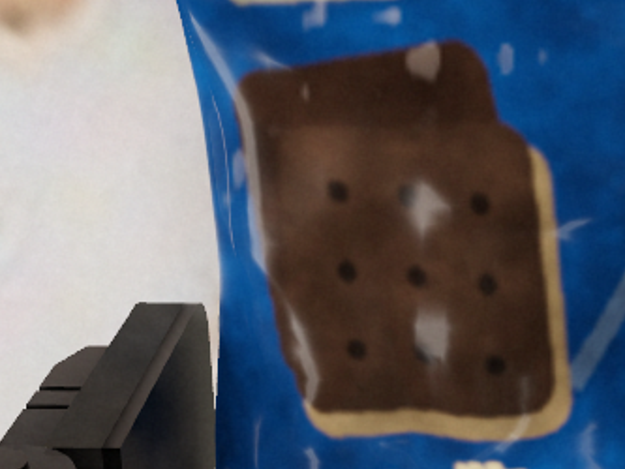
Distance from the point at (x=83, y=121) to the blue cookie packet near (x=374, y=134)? The distance is about 9.0 cm.
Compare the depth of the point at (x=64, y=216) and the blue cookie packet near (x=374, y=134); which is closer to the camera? The blue cookie packet near (x=374, y=134) is in front.
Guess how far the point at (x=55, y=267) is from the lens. 22.4 cm or so.
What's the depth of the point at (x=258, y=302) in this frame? About 14.1 cm.
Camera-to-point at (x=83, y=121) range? Estimated at 21.6 cm.
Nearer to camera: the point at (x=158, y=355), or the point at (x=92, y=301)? That would be the point at (x=158, y=355).
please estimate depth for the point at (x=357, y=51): Roughly 13.4 cm from the viewpoint.
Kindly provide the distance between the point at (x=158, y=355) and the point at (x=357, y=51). It's about 3.5 cm.
